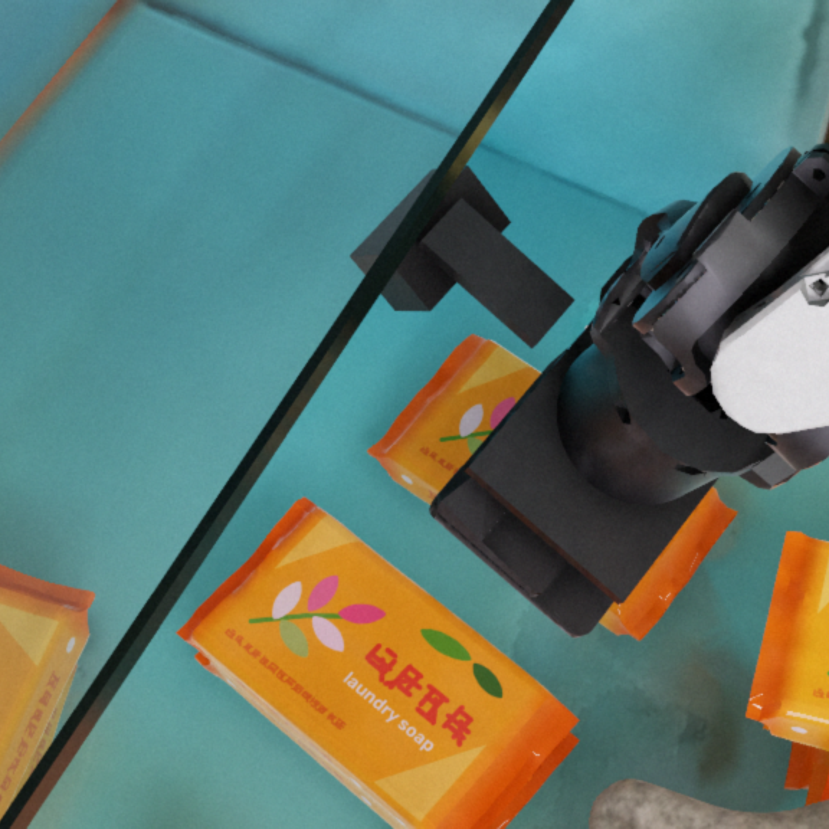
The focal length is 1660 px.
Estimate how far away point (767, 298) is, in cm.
39.1
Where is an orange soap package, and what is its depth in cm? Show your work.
Position in the image: (302, 662)
Edge pixels: (244, 564), (518, 794)
Size in pixels = √((518 − 244)² + (794 − 564)²) = 358 px
Real size ≈ 12.7 cm
Depth = focal length × real size ÷ size in pixels = 1660 × 12.7 ÷ 358 = 58.9 cm
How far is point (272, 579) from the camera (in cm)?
57.1
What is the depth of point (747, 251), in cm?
39.5
